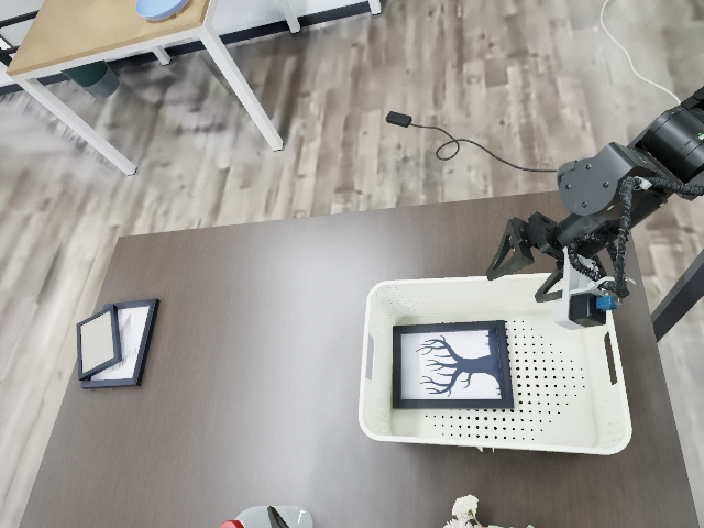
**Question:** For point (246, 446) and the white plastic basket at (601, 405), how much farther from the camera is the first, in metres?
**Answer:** Around 0.188 m.

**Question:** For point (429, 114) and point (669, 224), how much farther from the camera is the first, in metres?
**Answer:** Around 0.554 m.

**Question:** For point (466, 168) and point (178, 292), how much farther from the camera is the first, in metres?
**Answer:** Around 0.840 m.

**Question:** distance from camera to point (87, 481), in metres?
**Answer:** Around 0.932 m.

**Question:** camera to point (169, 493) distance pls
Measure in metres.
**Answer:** Around 0.869 m.

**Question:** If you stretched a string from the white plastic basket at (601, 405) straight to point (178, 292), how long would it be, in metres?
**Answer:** Around 0.903 m.

